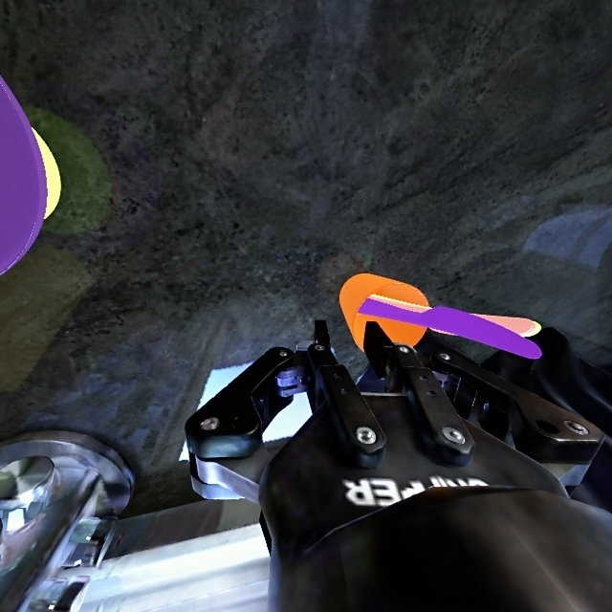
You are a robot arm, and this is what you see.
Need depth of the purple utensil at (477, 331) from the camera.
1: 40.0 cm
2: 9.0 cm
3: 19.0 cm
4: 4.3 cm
3: 19.0 cm

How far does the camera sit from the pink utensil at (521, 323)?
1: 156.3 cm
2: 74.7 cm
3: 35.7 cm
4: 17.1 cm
4: 17.1 cm

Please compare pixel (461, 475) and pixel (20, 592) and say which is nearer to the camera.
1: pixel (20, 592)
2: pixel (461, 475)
2: pixel (461, 475)

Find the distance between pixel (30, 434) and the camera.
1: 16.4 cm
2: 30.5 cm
2: 30.5 cm

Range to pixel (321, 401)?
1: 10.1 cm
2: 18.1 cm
1: 10.1 cm

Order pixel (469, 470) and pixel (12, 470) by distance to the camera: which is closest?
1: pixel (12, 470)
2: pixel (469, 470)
2: pixel (469, 470)

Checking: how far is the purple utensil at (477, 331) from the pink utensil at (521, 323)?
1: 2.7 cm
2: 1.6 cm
1: 2.7 cm

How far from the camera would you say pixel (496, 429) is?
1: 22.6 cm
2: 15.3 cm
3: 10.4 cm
3: 10.4 cm

